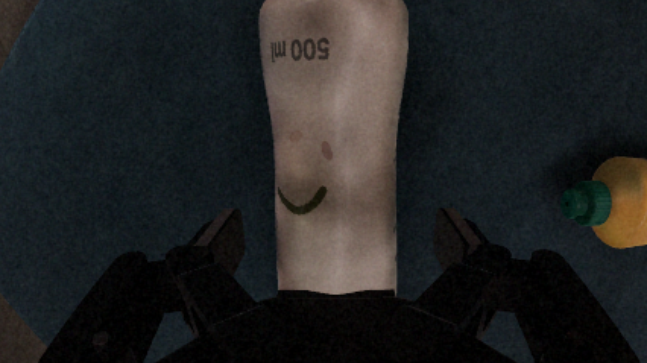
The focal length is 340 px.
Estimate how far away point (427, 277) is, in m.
0.223
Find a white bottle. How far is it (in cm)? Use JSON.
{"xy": [319, 50], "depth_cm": 11.2}
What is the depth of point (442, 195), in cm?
20.1
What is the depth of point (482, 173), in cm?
19.7
